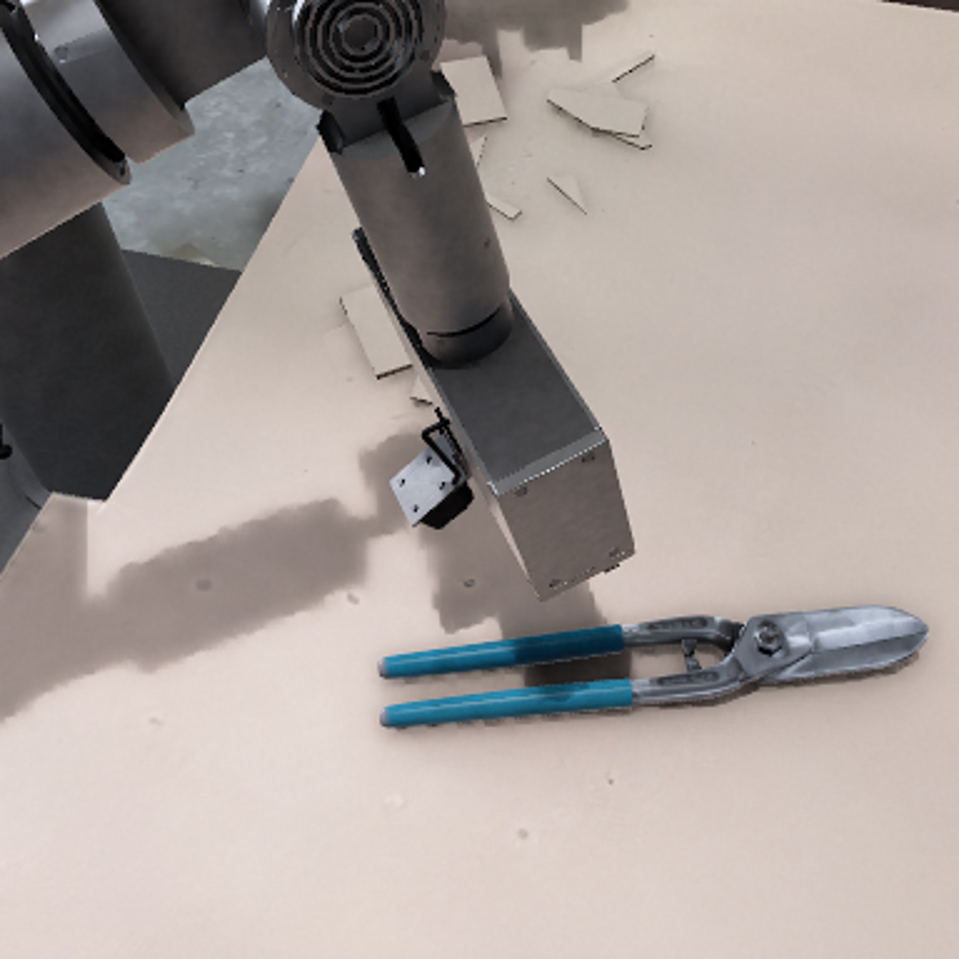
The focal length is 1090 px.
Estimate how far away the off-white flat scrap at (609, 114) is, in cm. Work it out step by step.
True size ≈ 6.7 cm
Endpoints: (554, 105), (644, 120)
Size in pixels = √((644 − 554)² + (120 − 105)²) = 91 px
Depth = focal length × true size / size in pixels = 1090 × 6.7 / 91 = 80.3 cm
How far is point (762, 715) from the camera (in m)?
0.547
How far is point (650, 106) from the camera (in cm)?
80.9
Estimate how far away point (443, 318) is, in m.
0.375
